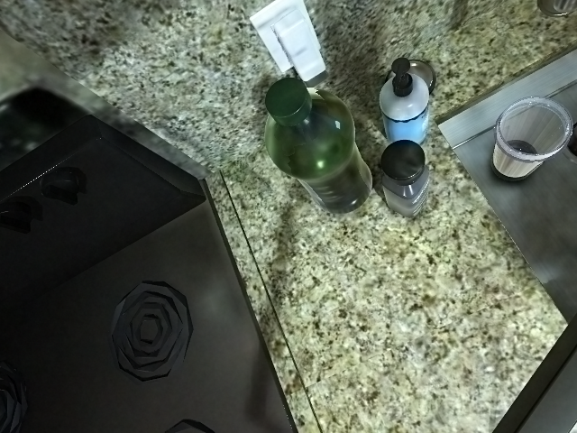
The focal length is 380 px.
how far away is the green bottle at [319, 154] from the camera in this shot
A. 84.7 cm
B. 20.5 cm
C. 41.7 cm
C
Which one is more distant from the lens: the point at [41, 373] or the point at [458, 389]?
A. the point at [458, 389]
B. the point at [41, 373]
B
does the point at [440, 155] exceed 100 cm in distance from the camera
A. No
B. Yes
A
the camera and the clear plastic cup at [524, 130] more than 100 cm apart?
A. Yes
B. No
B
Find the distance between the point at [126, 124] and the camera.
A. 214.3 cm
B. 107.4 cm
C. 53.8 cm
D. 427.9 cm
C
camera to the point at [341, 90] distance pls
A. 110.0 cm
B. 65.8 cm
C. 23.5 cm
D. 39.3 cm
B
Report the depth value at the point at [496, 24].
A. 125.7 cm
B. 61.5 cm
B
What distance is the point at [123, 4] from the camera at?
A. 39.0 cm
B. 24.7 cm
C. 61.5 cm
A
